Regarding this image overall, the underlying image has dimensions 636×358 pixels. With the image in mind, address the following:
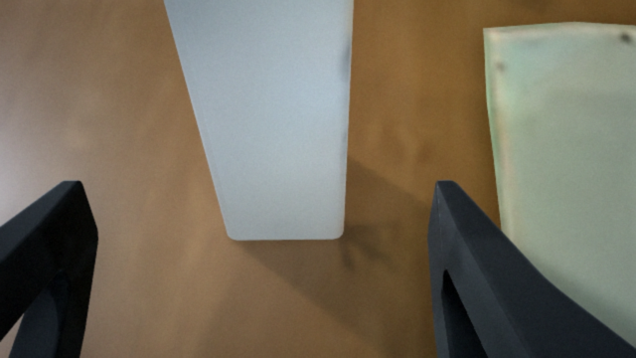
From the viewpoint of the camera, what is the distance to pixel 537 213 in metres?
0.155

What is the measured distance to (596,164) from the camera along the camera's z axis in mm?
161

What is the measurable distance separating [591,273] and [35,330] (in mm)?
111

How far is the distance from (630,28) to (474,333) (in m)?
0.123

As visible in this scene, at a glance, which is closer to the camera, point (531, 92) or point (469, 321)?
point (469, 321)

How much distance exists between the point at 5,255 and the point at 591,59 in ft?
0.503

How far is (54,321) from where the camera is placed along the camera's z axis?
0.104 metres

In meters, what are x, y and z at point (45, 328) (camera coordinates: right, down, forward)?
(-0.042, 0.023, 0.103)

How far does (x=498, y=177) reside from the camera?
16.0 cm

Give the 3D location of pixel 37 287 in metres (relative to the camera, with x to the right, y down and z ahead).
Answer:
(-0.039, 0.015, 0.094)

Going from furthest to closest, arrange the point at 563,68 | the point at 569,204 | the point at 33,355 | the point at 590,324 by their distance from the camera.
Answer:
the point at 563,68
the point at 569,204
the point at 33,355
the point at 590,324

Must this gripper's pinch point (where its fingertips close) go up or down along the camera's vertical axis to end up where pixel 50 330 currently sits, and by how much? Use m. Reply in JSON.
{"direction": "down", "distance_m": 0.019}

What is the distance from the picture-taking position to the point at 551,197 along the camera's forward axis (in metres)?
0.157

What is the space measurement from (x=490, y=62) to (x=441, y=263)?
3.57 inches

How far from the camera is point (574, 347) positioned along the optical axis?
68 mm

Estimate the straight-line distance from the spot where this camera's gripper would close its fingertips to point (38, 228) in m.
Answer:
0.037

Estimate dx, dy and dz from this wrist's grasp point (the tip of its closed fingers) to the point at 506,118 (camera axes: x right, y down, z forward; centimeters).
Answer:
(5.7, -2.0, 5.4)

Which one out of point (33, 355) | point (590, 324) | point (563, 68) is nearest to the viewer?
point (590, 324)

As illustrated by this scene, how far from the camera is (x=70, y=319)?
106 mm

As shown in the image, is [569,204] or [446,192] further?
[569,204]

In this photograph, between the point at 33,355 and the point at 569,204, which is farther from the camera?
the point at 569,204

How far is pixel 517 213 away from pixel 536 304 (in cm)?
8.2

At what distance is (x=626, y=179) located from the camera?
0.159 m

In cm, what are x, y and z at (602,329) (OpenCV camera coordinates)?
(3.0, 1.6, 7.1)

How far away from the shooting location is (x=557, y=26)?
187 millimetres

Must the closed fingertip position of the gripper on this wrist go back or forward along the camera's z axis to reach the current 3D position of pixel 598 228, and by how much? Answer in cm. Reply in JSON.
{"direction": "forward", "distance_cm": 3.6}
